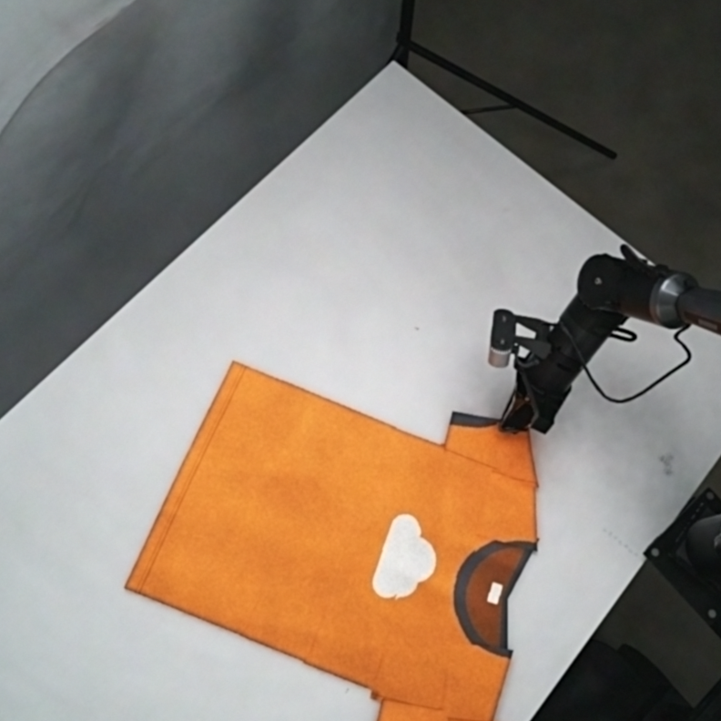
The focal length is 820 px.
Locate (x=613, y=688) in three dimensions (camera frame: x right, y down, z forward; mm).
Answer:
(458, 594, 1486)

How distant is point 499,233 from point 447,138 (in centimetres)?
16.3

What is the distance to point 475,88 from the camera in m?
2.077

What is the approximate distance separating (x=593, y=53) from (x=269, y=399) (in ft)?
5.156

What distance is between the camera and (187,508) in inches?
39.03

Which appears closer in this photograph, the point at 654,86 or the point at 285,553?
the point at 285,553

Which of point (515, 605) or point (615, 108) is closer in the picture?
point (515, 605)

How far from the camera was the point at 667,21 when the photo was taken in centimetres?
217.8

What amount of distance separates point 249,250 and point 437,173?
28.7cm

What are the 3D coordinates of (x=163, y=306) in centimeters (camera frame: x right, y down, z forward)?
(-25.5, -7.0, 107.2)

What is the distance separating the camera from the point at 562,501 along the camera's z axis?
1.023 meters

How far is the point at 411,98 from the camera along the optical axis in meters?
1.189

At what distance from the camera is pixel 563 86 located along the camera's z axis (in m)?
2.094

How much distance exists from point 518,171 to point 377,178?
204 millimetres

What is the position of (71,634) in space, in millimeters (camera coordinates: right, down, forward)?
(-326, 309, 948)

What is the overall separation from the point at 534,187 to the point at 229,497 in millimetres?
597

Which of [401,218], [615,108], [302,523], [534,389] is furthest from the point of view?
[615,108]

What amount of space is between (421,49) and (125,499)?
1.109 meters

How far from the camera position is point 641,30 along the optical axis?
2.164 meters

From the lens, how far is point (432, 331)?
1081 mm

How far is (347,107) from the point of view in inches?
46.37

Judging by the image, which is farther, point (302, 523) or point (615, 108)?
point (615, 108)

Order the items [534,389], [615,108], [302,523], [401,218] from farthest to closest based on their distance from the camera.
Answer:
[615,108]
[401,218]
[302,523]
[534,389]
